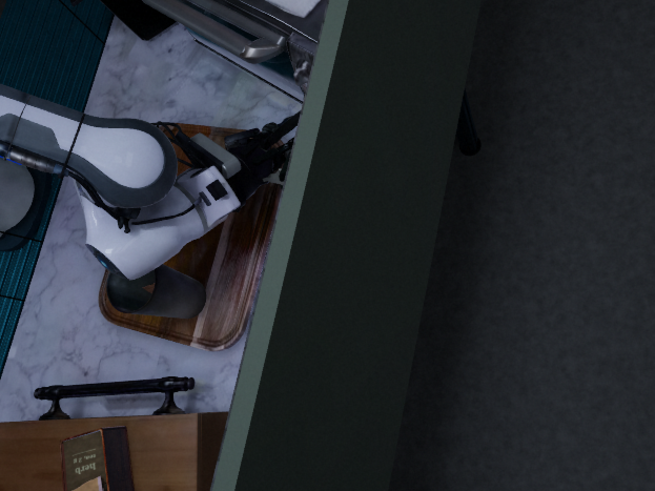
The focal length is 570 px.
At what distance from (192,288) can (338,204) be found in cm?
48.5

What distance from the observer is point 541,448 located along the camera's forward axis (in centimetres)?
152.9

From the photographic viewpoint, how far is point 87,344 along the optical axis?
106.6 cm

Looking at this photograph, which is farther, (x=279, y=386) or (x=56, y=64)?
(x=56, y=64)

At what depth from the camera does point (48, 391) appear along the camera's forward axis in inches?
37.79

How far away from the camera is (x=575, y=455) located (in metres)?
1.50

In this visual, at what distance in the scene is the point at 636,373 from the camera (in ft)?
4.90

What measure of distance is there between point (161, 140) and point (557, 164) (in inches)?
53.45

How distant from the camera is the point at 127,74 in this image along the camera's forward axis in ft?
3.92

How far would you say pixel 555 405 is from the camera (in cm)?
154.2

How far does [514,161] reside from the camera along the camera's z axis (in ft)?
5.69

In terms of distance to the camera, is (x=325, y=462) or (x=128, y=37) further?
(x=128, y=37)

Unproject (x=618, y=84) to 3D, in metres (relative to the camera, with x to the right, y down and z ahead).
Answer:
(0.864, -0.477, 1.680)

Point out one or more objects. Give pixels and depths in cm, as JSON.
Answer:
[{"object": "tea caddy", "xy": [111, 437], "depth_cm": 80.9}]

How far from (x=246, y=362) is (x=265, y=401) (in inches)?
1.38

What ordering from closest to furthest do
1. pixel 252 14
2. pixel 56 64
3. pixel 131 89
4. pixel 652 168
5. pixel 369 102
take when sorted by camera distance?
pixel 369 102
pixel 252 14
pixel 131 89
pixel 56 64
pixel 652 168

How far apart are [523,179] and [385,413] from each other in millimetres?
1138

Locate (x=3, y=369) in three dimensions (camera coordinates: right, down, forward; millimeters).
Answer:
(-643, 246, 1124)
